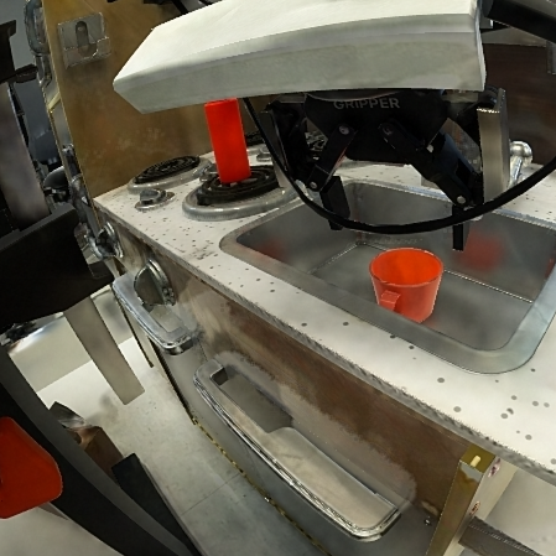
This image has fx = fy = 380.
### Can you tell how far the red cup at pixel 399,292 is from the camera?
265 mm

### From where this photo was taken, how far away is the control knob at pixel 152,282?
382 mm

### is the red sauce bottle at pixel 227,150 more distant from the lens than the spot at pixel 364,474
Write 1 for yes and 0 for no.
1

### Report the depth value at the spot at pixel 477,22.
59 mm

